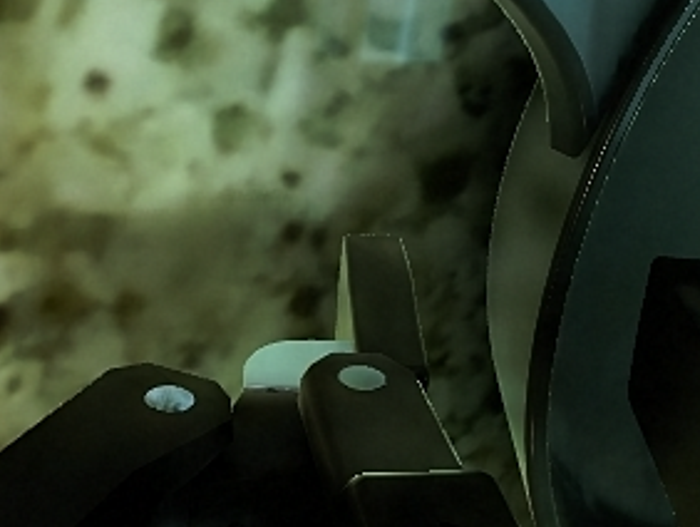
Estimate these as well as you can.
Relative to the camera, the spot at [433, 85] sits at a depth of 183mm.
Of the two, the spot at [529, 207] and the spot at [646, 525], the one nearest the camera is the spot at [529, 207].
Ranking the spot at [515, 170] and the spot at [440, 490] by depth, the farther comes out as the spot at [515, 170].
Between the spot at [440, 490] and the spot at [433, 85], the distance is 92mm.
